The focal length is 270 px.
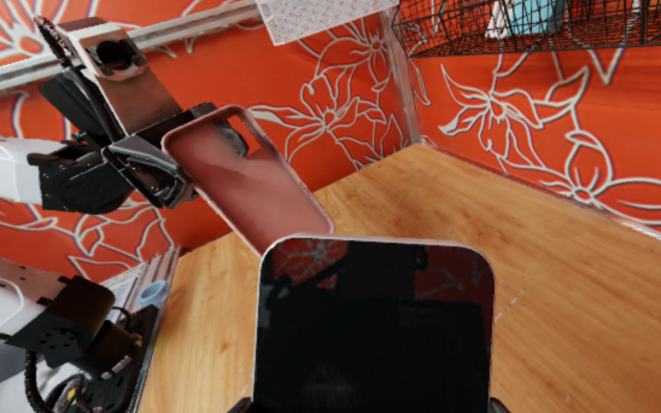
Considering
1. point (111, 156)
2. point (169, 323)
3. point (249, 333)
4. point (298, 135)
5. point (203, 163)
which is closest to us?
point (203, 163)

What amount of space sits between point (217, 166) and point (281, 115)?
50.7cm

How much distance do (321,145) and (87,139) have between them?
512mm

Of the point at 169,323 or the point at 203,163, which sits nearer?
the point at 203,163

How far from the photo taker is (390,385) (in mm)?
78

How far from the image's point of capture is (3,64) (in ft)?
1.906

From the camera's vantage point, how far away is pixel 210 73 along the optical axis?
25.52 inches

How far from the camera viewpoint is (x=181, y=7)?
0.592 metres

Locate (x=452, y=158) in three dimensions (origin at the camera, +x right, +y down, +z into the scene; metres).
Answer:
(0.330, -0.122, 0.636)

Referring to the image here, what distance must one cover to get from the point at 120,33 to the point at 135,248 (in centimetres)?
65.7

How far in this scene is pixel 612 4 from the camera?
259 mm

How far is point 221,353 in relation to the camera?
44.2 cm

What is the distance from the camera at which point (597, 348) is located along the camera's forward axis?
0.747ft

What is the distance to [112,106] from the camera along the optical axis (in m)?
0.266

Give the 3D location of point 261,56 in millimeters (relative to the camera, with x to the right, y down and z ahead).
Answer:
(-136, -343, 655)

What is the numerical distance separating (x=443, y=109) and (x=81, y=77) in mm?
655

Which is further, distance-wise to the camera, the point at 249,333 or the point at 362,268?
the point at 249,333
